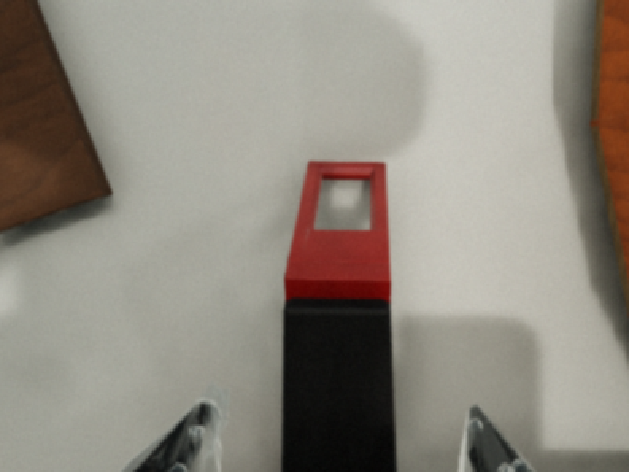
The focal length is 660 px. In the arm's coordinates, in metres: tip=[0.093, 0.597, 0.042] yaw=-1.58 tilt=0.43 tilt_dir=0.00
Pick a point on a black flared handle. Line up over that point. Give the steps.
Black flared handle: pixel (329, 345)
Where the gripper would land: (341, 417)
Error right in the picture: about -0.002 m
Error up in the picture: about 0.014 m
Picture right, in the arm's axes = (cos(yaw), sin(yaw)) = (cos(-1.58), sin(-1.58)) = (-0.009, -1.000)
Picture up, in the arm's axes = (-sin(yaw), cos(yaw)) = (1.000, -0.009)
Move = error right * picture right + error up * picture up = -0.002 * (-0.009, -1.000) + 0.014 * (1.000, -0.009) = (0.014, 0.002) m
Goal = tip + move = (0.093, 0.597) + (0.014, 0.002) = (0.107, 0.599) m
Distance to move = sqrt(0.014^2 + 0.002^2) = 0.014 m
Lined up before moving (within 0.02 m)? 0.014 < 0.02, so yes
